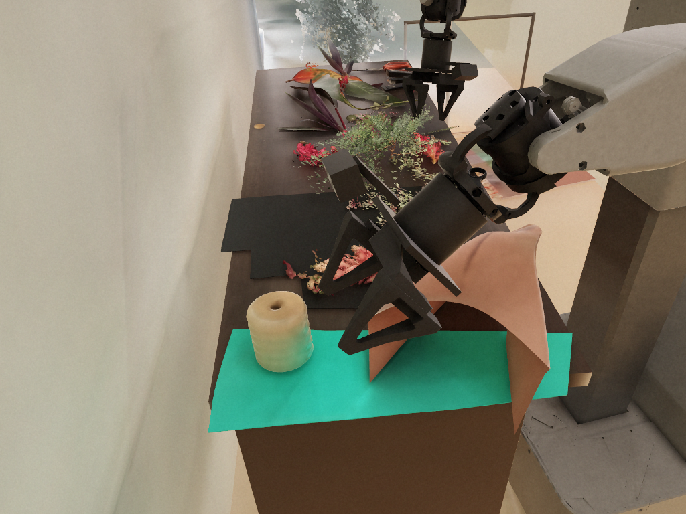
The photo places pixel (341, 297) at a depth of seventy-nine centimetres.
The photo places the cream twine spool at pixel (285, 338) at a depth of sixty-four centimetres.
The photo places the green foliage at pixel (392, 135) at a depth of ninety-eight centimetres.
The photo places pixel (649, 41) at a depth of forty-one centimetres.
